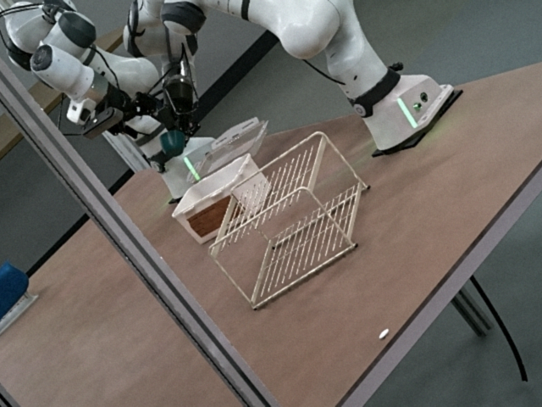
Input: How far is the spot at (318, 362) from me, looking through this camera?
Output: 3.25 metres, roughly.
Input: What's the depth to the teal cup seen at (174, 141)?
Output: It's about 4.29 metres away.
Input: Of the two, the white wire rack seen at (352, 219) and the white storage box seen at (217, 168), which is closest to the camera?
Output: Should be the white wire rack.
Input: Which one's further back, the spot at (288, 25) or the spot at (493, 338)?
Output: That's the spot at (493, 338).
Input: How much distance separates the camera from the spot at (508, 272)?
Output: 4.91 metres from the camera.
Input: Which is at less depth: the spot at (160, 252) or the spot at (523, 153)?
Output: The spot at (523, 153) is closer to the camera.
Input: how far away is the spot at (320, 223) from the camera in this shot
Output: Around 3.91 metres.
